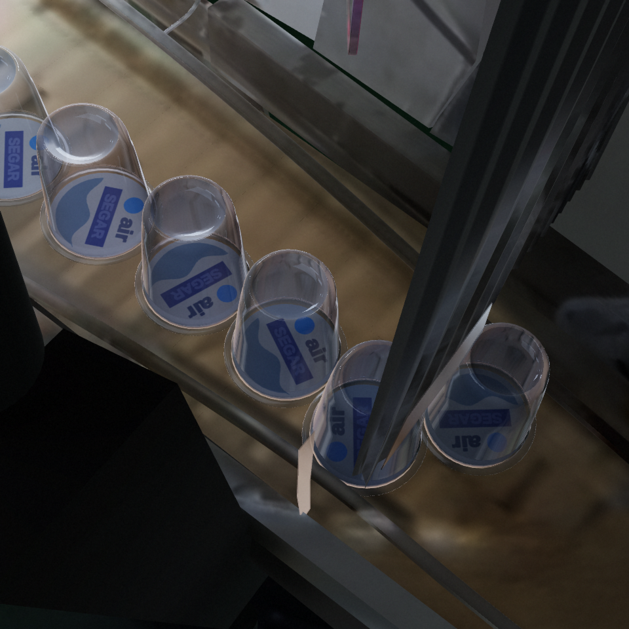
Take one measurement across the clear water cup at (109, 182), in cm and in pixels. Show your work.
True span ≈ 6.1 cm
Edge pixels: (41, 186), (147, 181)
Apparent span = √((147 - 41)² + (186 - 181)²) = 106 px
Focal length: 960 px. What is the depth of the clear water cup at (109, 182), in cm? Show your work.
Depth = focal length × true span / apparent span = 960 × 6.1 / 106 = 55.2 cm
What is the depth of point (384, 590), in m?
0.512
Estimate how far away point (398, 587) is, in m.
0.513
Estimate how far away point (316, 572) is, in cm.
52.6
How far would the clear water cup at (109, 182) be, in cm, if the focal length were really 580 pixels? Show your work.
Depth = focal length × true span / apparent span = 580 × 6.1 / 106 = 33.4 cm
